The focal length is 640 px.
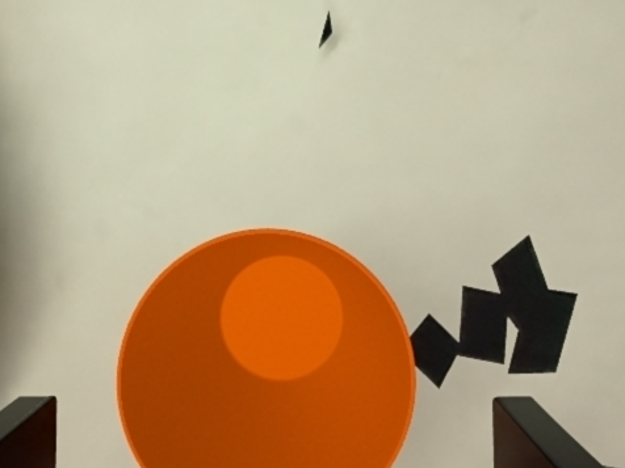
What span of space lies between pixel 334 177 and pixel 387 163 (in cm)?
2.2

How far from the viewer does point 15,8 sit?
0.243 meters

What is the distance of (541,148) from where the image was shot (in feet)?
0.814

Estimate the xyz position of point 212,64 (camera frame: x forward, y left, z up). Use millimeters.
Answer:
(245, 40, 68)

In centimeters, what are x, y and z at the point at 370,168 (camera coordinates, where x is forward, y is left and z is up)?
(24.9, -2.3, 2.7)

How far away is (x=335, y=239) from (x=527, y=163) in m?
0.081

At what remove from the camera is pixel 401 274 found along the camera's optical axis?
25.2 cm

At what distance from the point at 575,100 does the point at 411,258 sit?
9.0cm

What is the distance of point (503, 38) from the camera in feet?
0.802

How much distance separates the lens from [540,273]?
25.2cm

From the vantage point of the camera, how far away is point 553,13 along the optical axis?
244 millimetres

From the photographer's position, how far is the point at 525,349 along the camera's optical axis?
0.254m

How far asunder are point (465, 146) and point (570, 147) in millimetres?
41

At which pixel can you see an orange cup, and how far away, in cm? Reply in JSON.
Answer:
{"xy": [237, 437], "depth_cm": 21.6}

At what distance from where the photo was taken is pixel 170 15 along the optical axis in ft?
0.798
